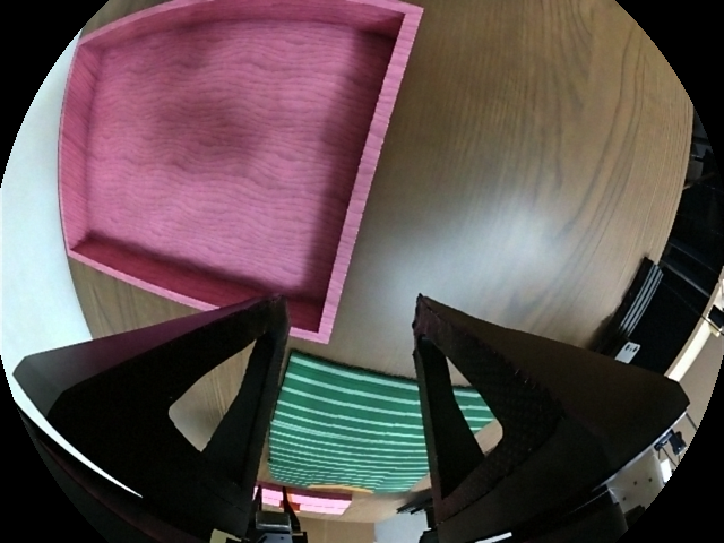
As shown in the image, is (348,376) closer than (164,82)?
No

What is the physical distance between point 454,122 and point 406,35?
70 millimetres

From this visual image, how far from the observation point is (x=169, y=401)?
0.028m

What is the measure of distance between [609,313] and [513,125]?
280 millimetres

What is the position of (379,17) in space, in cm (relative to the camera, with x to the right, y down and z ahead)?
(1.0, -14.1, 9.2)

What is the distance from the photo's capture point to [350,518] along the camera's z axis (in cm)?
66.2

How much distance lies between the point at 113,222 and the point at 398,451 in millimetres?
467

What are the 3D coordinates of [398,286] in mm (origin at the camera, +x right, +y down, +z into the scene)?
(29, 12, 197)

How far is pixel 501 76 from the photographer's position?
4.89 inches

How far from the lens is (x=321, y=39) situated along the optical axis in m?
0.113

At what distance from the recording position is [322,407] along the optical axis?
0.858 feet

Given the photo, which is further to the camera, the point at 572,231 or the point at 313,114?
the point at 572,231

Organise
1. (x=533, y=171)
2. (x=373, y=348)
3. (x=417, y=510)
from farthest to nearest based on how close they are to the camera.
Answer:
(x=417, y=510)
(x=373, y=348)
(x=533, y=171)

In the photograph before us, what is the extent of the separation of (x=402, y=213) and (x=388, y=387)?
17.5 cm

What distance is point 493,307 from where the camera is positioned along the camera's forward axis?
0.681 ft

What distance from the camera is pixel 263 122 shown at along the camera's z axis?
0.138 meters

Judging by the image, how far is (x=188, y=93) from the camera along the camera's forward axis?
0.122 meters
